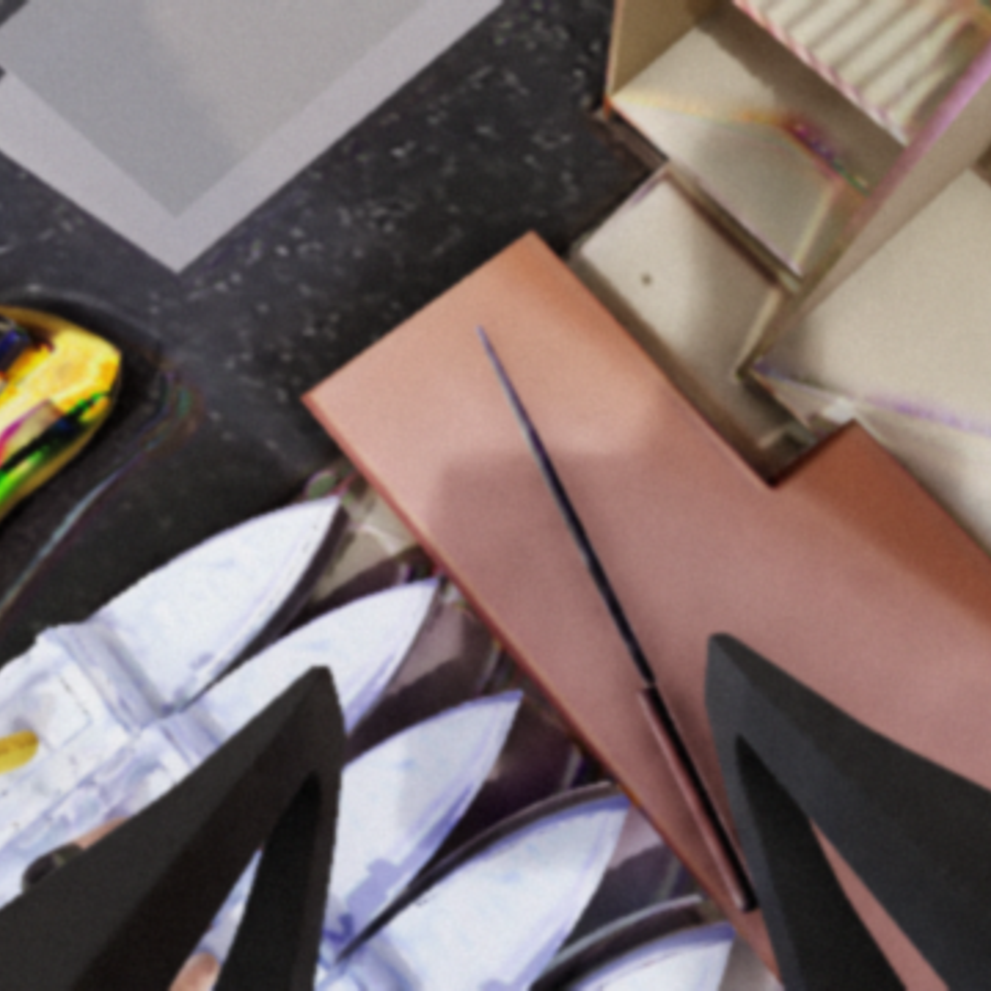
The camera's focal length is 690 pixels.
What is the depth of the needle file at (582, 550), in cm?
14.0
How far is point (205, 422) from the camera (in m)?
0.184
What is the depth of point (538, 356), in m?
0.157
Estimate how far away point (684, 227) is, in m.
0.192
